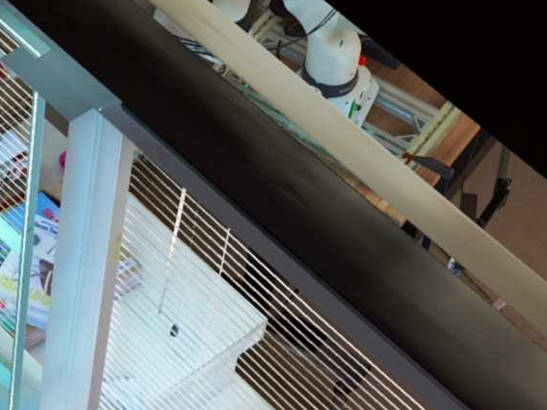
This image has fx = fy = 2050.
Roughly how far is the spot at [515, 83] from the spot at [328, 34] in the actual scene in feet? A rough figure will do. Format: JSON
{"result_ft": 7}
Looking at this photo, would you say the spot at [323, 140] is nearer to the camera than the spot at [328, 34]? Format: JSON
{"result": true}
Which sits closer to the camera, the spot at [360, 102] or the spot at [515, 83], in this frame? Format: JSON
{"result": "spot at [515, 83]"}
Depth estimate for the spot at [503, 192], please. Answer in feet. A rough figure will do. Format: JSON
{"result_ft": 14}
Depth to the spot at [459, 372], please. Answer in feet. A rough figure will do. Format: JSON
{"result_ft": 8}
